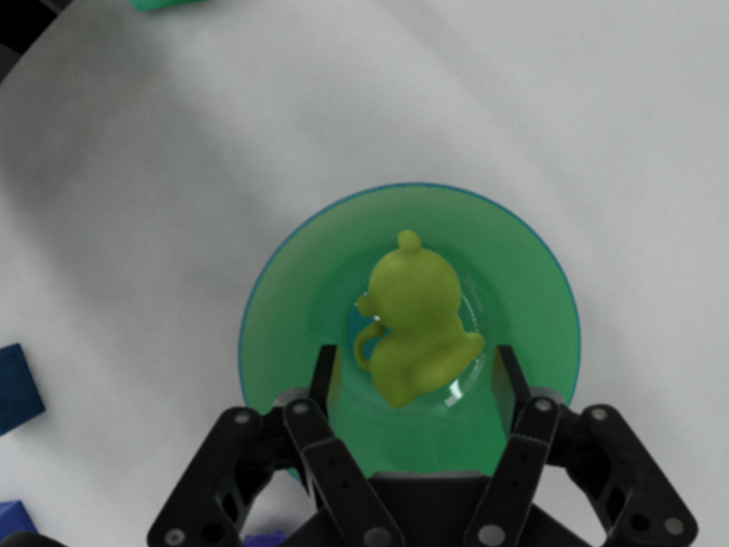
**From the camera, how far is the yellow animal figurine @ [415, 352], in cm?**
23.3 centimetres

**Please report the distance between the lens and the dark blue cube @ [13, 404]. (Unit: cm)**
23.2 centimetres

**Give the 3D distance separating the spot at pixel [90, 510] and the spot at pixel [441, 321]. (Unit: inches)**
11.9 inches

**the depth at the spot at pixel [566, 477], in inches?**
10.7 inches

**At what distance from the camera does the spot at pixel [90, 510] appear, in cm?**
26.8 centimetres

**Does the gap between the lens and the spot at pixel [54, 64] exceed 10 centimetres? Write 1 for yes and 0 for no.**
1

